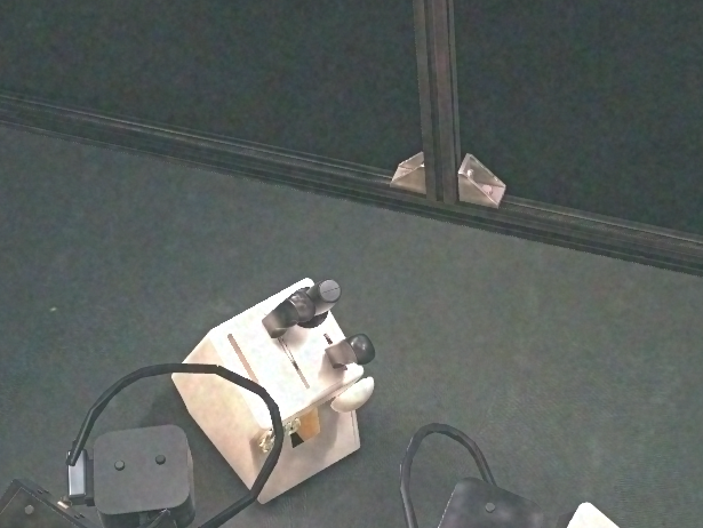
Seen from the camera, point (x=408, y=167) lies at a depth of 1.4 m.
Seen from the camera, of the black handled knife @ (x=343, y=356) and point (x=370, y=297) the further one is point (x=370, y=297).
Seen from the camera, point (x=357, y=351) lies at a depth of 1.1 m.
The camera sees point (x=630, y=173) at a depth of 1.3 m.
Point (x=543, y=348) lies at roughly 1.3 m from the camera.
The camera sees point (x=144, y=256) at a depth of 1.4 m.
